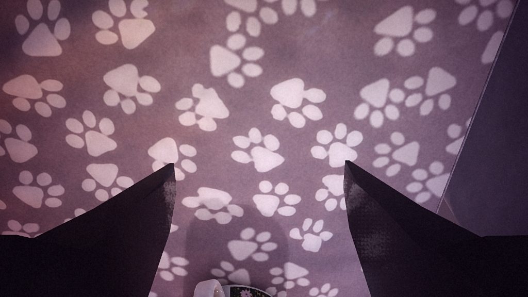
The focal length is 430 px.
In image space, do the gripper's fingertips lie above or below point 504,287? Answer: above
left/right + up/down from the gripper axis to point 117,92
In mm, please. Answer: left 84 mm, down 13 mm
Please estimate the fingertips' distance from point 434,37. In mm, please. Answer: 149 mm
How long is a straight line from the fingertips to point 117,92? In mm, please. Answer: 142 mm
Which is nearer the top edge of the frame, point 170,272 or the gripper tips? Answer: the gripper tips
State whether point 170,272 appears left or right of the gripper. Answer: left
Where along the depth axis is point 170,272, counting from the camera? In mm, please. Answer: 324 mm
